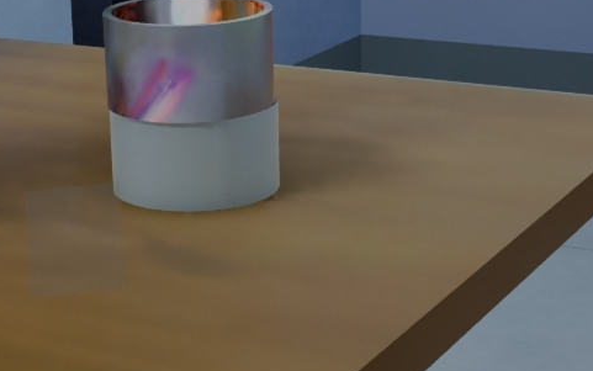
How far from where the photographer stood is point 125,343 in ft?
1.972

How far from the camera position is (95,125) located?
918mm

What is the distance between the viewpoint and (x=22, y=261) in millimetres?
691

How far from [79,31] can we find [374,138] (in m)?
0.598

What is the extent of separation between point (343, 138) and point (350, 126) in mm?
27

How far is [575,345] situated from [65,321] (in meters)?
1.992

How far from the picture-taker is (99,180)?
80.9cm

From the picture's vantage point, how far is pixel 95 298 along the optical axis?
64.7 centimetres

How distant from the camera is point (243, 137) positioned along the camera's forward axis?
2.475 feet

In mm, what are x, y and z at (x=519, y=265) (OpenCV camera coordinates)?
(102, 37, 726)

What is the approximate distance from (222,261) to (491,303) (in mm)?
120

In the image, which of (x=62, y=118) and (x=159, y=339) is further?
(x=62, y=118)

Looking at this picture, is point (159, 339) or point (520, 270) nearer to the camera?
point (159, 339)

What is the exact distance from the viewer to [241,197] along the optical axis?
0.762m

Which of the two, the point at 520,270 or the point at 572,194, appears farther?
the point at 572,194

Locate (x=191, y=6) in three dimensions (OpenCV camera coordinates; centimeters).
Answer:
(-5.4, -9.3, 80.5)

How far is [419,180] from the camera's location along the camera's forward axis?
802 mm

